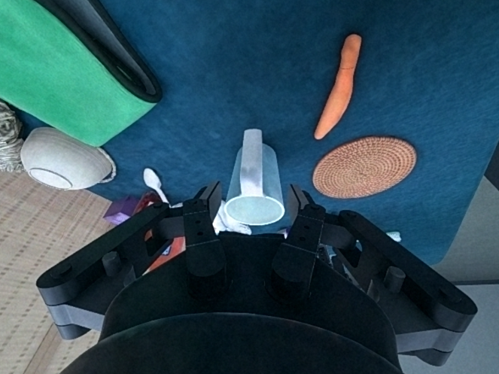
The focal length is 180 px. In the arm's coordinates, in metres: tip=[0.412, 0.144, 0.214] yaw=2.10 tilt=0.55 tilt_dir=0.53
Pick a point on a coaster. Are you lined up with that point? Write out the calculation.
Coaster: at (387, 161)
Where the gripper would land: (258, 106)
Gap right in the image ≈ 0.208 m
Gap up in the image ≈ -0.084 m
Image right, in the arm's axes = (cos(yaw), sin(yaw)) = (cos(2.10), sin(2.10)) = (-0.505, 0.863)
Image up, in the arm's axes = (-sin(yaw), cos(yaw)) = (-0.863, -0.505)
Move = gap right * image right + gap up * image up = 0.208 * (-0.505, 0.863) + (-0.084) * (-0.863, -0.505) = (-0.033, 0.222) m
Target = tip + move = (0.412, 0.144) + (-0.033, 0.222) = (0.379, 0.366) m
Length of the move = sqrt((-0.033)^2 + 0.222^2) = 0.224 m
Lined up (within 0.02 m)? 0.224 >= 0.02, so no
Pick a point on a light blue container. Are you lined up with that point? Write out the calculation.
Light blue container: at (259, 180)
Where the gripper would land: (258, 106)
Gap right in the image ≈ 0.005 m
Gap up in the image ≈ -0.026 m
Image right, in the arm's axes = (cos(yaw), sin(yaw)) = (cos(2.10), sin(2.10)) = (-0.505, 0.863)
Image up, in the arm's axes = (-sin(yaw), cos(yaw)) = (-0.863, -0.505)
Move = gap right * image right + gap up * image up = 0.005 * (-0.505, 0.863) + (-0.026) * (-0.863, -0.505) = (0.020, 0.017) m
Target = tip + move = (0.412, 0.144) + (0.020, 0.017) = (0.432, 0.161) m
Length of the move = sqrt(0.020^2 + 0.017^2) = 0.026 m
Lined up (within 0.02 m)? 0.026 >= 0.02, so no
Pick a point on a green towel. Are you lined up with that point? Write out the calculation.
Green towel: at (59, 38)
Where the gripper would land: (258, 106)
Gap right in the image ≈ -0.186 m
Gap up in the image ≈ 0.075 m
Image right, in the arm's axes = (cos(yaw), sin(yaw)) = (cos(2.10), sin(2.10)) = (-0.505, 0.863)
Image up, in the arm's axes = (-sin(yaw), cos(yaw)) = (-0.863, -0.505)
Move = gap right * image right + gap up * image up = -0.186 * (-0.505, 0.863) + 0.075 * (-0.863, -0.505) = (0.029, -0.198) m
Target = tip + move = (0.412, 0.144) + (0.029, -0.198) = (0.441, -0.054) m
Length of the move = sqrt(0.029^2 + (-0.198)^2) = 0.200 m
Lined up (within 0.02 m)? 0.200 >= 0.02, so no
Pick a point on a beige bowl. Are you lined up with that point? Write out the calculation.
Beige bowl: at (46, 144)
Where the gripper would land: (258, 106)
Gap right in the image ≈ -0.307 m
Gap up in the image ≈ -0.052 m
Image right, in the arm's axes = (cos(yaw), sin(yaw)) = (cos(2.10), sin(2.10)) = (-0.505, 0.863)
Image up, in the arm's axes = (-sin(yaw), cos(yaw)) = (-0.863, -0.505)
Move = gap right * image right + gap up * image up = -0.307 * (-0.505, 0.863) + (-0.052) * (-0.863, -0.505) = (0.200, -0.239) m
Target = tip + move = (0.412, 0.144) + (0.200, -0.239) = (0.612, -0.095) m
Length of the move = sqrt(0.200^2 + (-0.239)^2) = 0.312 m
Lined up (within 0.02 m)? 0.312 >= 0.02, so no
